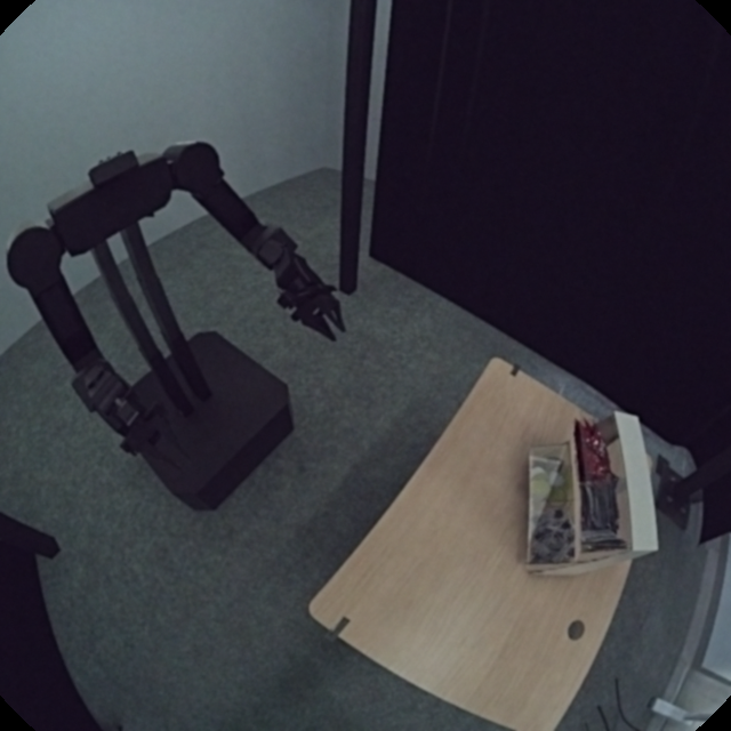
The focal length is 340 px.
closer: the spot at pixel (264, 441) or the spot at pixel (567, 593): The spot at pixel (567, 593).
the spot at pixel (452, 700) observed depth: 15.4 inches.
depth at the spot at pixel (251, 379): 51.2 inches.
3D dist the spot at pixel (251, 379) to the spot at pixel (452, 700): 48.5 inches.
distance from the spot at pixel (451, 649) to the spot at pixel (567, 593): 10.9 inches.
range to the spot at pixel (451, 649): 18.2 inches.
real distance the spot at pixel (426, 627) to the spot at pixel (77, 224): 39.4 inches.
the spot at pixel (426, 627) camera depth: 19.3 inches.
